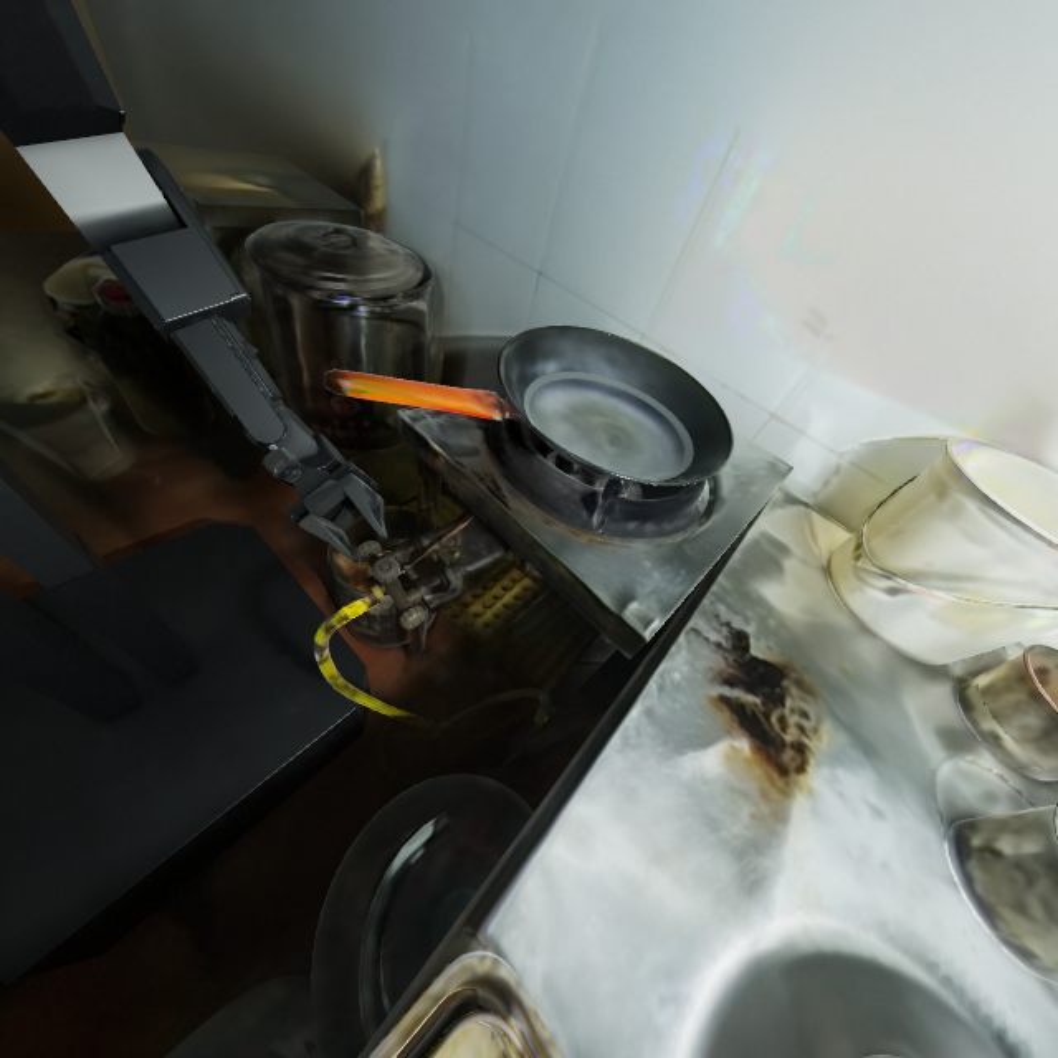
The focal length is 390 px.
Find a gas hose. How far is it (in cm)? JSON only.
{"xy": [347, 610], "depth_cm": 44.1}
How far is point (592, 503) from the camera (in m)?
0.472
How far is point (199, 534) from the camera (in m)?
0.951
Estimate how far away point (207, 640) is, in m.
0.811
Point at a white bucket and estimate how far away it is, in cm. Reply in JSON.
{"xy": [984, 574], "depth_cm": 45.0}
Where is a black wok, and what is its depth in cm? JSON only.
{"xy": [602, 428], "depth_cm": 56.4}
